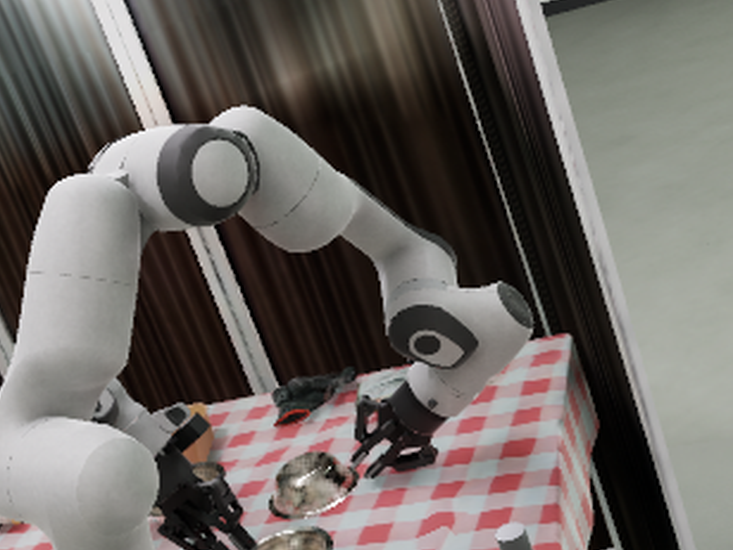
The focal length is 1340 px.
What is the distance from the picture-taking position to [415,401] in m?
1.705

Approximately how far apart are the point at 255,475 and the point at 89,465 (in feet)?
2.451

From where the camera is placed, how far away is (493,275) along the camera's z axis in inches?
90.73

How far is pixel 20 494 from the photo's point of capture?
50.45 inches

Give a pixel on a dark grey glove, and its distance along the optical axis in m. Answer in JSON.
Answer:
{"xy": [296, 394], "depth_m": 2.117}

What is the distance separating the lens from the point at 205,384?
2.384 metres

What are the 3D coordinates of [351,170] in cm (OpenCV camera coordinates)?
(-2.6, -17.4, 222.5)

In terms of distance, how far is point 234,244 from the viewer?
2253mm

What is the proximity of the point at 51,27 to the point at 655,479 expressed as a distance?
46.52 inches

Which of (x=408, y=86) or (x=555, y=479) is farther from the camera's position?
(x=408, y=86)

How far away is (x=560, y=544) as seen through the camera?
1549mm

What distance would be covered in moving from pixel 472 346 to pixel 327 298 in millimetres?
709

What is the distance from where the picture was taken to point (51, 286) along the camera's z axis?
4.269ft

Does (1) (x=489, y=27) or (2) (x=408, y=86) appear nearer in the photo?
(1) (x=489, y=27)

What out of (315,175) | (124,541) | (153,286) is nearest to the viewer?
(124,541)

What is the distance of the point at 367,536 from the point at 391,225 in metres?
0.399

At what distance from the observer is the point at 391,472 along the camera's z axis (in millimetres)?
1828

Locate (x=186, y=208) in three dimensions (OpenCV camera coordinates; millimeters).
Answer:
(-179, -66, 1330)
